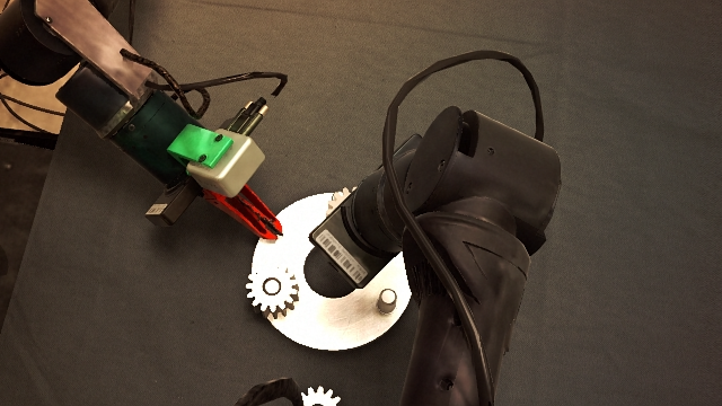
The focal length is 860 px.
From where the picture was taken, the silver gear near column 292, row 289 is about 692 mm away.
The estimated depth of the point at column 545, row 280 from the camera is 734 mm.
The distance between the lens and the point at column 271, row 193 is 757 mm.
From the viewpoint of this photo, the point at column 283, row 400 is 694 mm away.
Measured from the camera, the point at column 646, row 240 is 749 mm away.
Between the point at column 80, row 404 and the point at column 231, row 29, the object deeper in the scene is the point at column 231, row 29.
